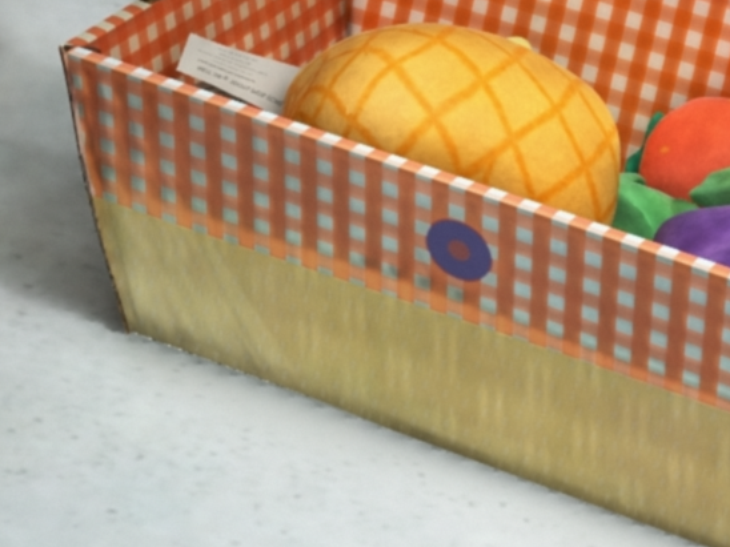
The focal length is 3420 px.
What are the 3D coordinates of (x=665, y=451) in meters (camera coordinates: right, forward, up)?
(0.086, 0.976, -0.051)

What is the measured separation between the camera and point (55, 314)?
107.0 centimetres

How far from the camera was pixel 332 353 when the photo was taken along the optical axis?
1023 millimetres

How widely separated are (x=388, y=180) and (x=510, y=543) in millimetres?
111

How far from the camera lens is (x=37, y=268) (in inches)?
43.08

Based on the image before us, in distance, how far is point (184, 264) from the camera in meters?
1.03

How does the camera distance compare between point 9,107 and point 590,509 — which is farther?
point 9,107

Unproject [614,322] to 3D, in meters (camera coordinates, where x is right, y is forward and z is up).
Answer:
(0.070, 0.955, -0.014)

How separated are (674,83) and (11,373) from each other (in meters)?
0.24

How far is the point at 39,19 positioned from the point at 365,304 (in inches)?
11.81

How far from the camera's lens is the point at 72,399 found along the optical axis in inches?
40.41

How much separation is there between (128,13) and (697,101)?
18.3cm

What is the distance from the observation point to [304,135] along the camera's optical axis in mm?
974

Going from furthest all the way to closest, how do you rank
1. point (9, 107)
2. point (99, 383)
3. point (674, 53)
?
point (9, 107)
point (674, 53)
point (99, 383)

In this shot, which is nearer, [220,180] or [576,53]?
[220,180]

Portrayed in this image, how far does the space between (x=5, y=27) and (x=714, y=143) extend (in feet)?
1.02

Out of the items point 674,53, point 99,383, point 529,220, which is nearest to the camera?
point 529,220

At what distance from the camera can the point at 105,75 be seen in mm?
1001

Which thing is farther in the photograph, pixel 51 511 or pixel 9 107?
pixel 9 107

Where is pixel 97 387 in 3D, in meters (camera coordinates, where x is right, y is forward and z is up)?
(-0.081, 1.034, -0.035)

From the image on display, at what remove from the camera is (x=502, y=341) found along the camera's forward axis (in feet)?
3.22

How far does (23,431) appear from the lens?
1.01 m

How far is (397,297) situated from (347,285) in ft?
0.06
